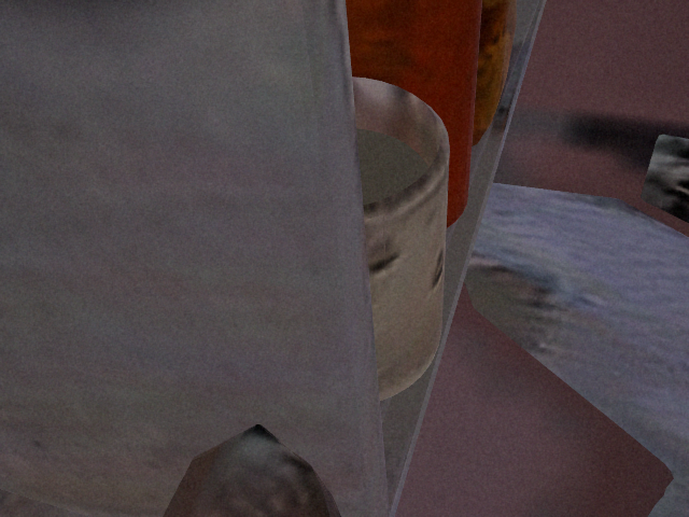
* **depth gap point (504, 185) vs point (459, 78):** 7.2 in
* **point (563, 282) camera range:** 18.2 in
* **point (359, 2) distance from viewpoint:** 12.3 in
